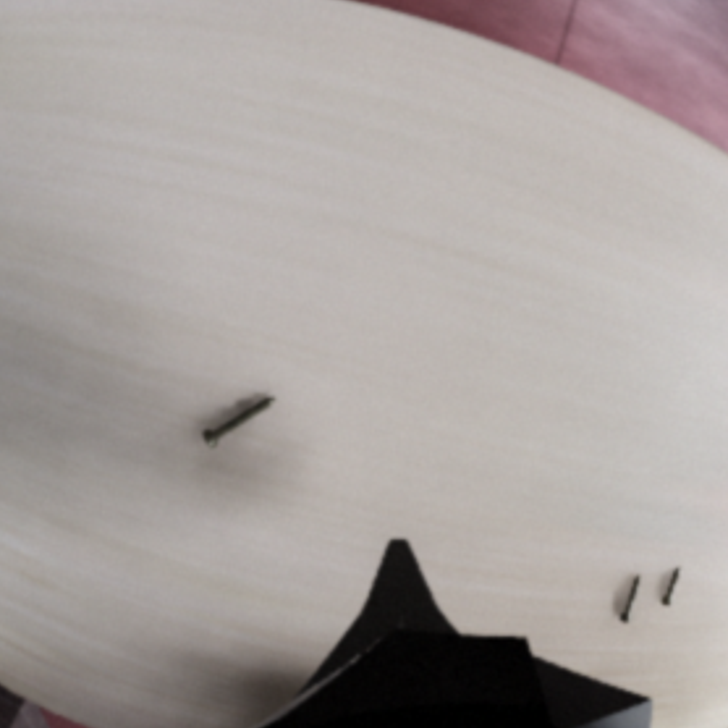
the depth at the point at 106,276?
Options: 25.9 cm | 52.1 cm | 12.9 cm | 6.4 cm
12.9 cm
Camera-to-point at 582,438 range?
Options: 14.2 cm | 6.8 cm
14.2 cm
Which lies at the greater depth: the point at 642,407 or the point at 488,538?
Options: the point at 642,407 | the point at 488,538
the point at 488,538
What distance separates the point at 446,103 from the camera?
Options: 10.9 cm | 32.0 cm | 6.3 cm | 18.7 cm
10.9 cm
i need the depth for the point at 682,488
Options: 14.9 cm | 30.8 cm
14.9 cm
